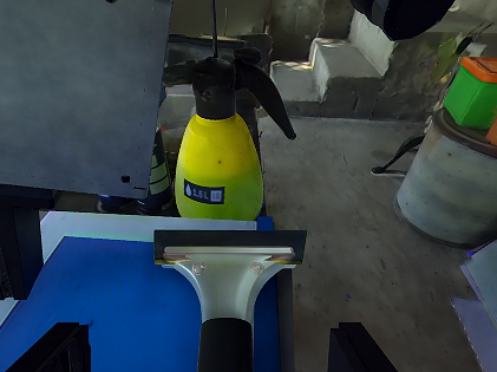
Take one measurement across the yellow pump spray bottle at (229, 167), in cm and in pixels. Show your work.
True size ≈ 11.9 cm
Opposite edges: (177, 167), (260, 167)
Size in pixels = 260 − 177 = 83 px
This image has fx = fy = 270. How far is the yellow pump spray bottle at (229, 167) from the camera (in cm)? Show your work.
Distance from the camera = focal length × true size ÷ size in pixels = 270 × 11.9 ÷ 83 = 38.7 cm
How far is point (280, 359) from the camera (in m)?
0.152
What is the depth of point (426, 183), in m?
1.102
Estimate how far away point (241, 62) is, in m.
0.312
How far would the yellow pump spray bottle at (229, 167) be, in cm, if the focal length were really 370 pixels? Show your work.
Distance from the camera = focal length × true size ÷ size in pixels = 370 × 11.9 ÷ 83 = 53.0 cm
